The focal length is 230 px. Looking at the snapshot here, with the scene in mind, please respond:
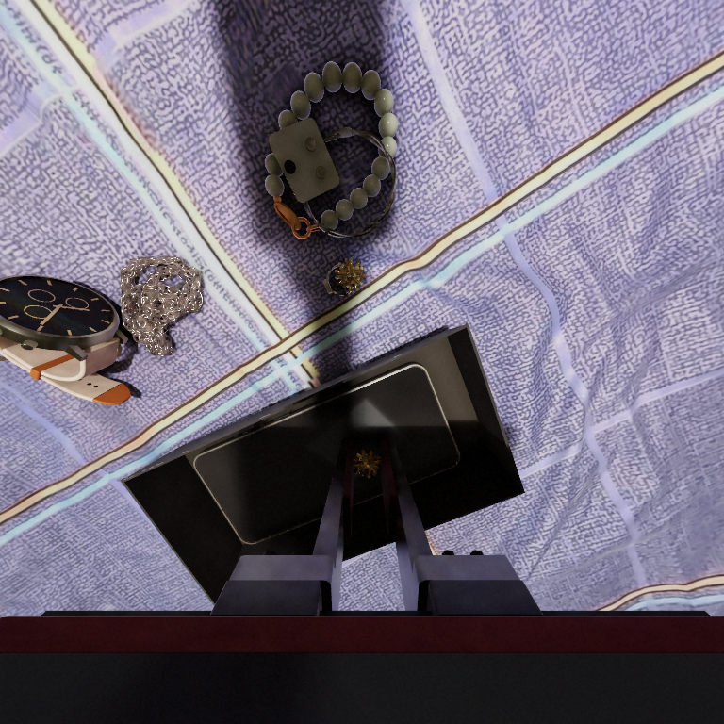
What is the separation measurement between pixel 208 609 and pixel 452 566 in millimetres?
251

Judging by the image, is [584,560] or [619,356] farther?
[584,560]

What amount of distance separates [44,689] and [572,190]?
245 millimetres

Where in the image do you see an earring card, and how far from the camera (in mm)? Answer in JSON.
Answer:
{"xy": [302, 162], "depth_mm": 117}

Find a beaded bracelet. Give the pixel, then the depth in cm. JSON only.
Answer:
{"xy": [387, 123], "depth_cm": 11.4}

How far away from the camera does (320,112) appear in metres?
0.119

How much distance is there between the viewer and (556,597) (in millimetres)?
188

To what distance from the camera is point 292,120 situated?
114 millimetres

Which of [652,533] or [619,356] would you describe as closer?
[619,356]

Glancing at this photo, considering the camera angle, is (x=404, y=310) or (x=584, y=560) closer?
(x=404, y=310)

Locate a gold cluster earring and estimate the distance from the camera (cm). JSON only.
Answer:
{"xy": [370, 464], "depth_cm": 13.3}

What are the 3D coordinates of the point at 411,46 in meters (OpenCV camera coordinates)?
(0.024, -0.153, 0.114)

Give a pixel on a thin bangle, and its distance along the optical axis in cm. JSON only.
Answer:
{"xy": [341, 132], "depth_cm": 11.8}

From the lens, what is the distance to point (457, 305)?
5.80 inches

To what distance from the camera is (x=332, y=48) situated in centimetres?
11.3

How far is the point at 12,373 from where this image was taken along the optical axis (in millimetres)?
145

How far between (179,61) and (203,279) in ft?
0.327

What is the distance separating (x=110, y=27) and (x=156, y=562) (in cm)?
32.2

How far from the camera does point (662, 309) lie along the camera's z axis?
0.146 metres

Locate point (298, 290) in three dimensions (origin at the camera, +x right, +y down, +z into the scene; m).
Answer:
(-0.039, -0.044, 0.145)

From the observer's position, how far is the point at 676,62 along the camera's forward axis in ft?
0.378

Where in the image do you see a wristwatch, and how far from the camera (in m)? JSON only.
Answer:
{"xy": [74, 330], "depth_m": 0.118}
